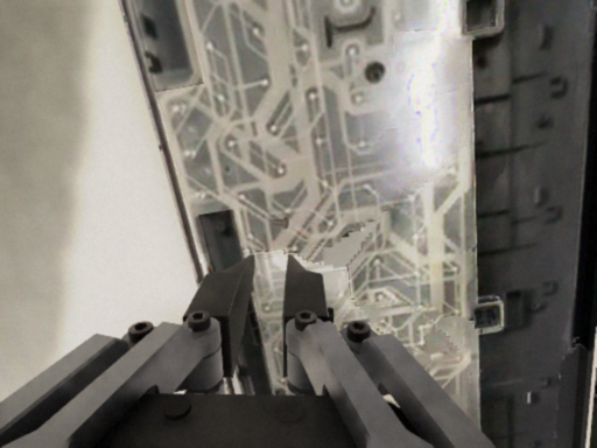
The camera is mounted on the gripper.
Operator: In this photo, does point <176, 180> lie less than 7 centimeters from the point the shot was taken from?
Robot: nope
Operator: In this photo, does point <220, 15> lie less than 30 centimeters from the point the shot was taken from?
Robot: yep
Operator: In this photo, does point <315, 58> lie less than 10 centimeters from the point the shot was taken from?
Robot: nope
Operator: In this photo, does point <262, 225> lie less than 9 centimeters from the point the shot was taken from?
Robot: nope
